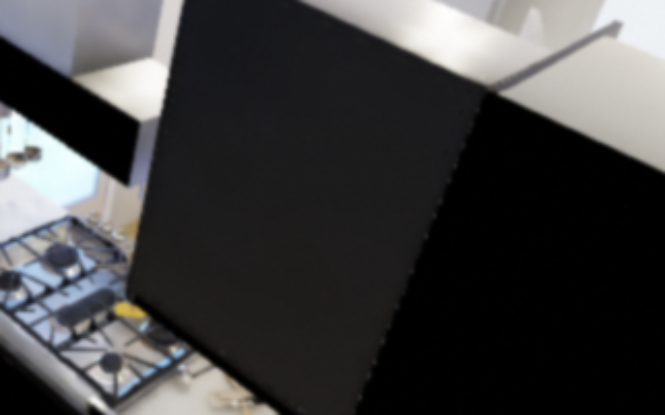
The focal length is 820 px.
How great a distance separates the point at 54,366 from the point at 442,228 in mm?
1363

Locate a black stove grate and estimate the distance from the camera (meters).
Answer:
[112, 399], 2.278 meters

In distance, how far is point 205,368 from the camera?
2546mm

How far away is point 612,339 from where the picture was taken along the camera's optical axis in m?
1.332

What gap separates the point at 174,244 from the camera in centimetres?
179.6

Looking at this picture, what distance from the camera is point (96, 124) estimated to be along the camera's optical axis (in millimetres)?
1820

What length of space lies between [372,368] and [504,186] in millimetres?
476

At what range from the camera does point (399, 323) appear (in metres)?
1.540

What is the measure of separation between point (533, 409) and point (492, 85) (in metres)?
0.557

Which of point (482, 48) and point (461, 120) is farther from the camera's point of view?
point (482, 48)

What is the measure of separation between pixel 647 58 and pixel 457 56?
53.8cm

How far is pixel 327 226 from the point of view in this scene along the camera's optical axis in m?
1.554

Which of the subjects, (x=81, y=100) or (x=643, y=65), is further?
(x=81, y=100)

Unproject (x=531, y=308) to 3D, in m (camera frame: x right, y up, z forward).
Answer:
(0.324, -0.165, 1.388)

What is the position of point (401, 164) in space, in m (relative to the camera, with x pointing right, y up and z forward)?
(0.118, 0.075, 1.427)

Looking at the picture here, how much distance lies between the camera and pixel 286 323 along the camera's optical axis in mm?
1688

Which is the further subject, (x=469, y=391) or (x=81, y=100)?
(x=81, y=100)

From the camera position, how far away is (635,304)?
4.248 ft
